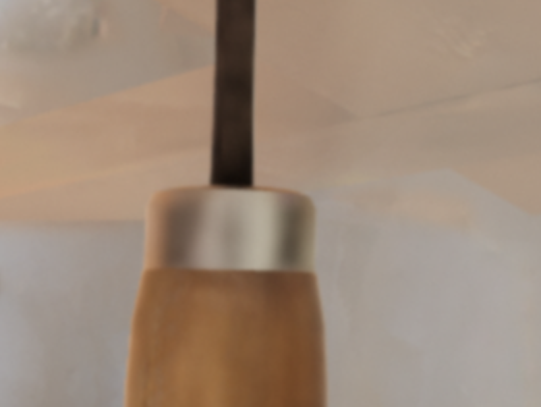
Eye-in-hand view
- Report the depth value at the surface at (212,360). Answer in millimeters.
- About 116 mm.
- In the actual world, the surface at (212,360) is how far from the wooden handled hand fork seen at (224,333)? Answer in millimeters.
- About 3 mm.
- How far is it from the surface at (266,354) over to the surface at (243,287)? Answer in millimeters.
- About 7 mm.
- depth of the wooden handled hand fork seen at (224,333)
Answer in millimeters.
- About 116 mm.
- So how far away from us is the surface at (245,86) in this picture? Answer in millimeters.
- About 126 mm.
